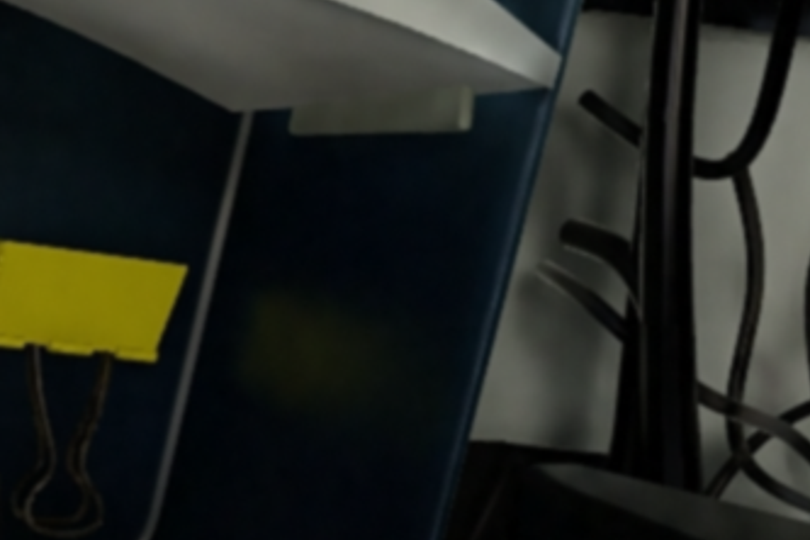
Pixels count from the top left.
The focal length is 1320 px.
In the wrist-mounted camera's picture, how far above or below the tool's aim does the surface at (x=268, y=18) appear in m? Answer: up 0.040
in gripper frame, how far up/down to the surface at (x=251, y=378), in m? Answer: down 0.020
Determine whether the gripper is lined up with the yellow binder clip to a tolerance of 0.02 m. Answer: no
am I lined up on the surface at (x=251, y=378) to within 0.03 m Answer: yes
